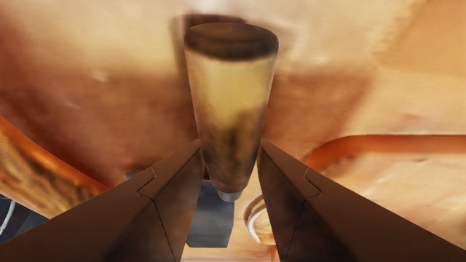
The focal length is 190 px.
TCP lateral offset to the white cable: left: 320mm
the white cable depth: 271mm
